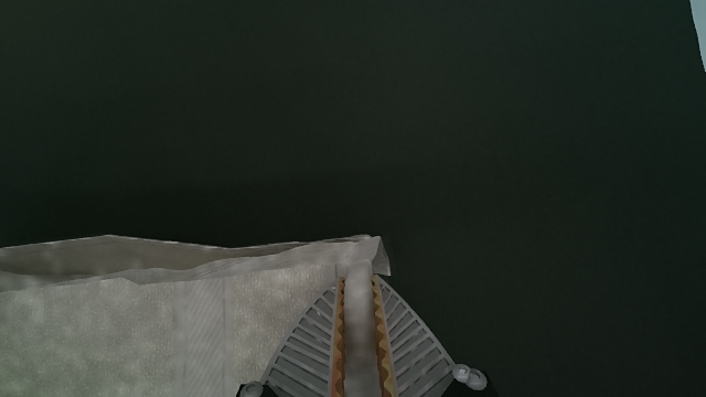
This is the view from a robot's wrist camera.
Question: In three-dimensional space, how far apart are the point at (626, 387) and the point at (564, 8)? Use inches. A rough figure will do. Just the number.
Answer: 13

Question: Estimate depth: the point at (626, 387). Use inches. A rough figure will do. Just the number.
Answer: 9

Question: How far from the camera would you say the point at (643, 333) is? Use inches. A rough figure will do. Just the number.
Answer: 9

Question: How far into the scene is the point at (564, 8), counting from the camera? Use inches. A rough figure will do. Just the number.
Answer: 11

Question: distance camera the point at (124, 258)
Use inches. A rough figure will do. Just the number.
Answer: 10

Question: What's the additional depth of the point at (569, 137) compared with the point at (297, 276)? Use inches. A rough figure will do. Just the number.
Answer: 6

